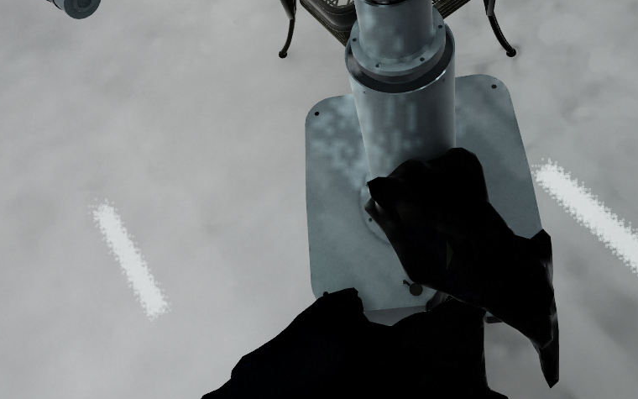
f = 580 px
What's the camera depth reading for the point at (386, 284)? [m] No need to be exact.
1.22 metres

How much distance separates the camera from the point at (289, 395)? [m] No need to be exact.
1.15 metres

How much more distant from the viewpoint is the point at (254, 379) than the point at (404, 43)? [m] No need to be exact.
0.39 metres

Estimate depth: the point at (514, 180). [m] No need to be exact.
1.27 metres

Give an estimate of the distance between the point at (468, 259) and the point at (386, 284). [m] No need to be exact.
0.36 metres

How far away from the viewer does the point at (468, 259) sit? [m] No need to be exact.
0.88 metres

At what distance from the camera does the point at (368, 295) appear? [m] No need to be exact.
1.22 metres

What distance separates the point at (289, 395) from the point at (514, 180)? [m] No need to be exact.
0.66 metres

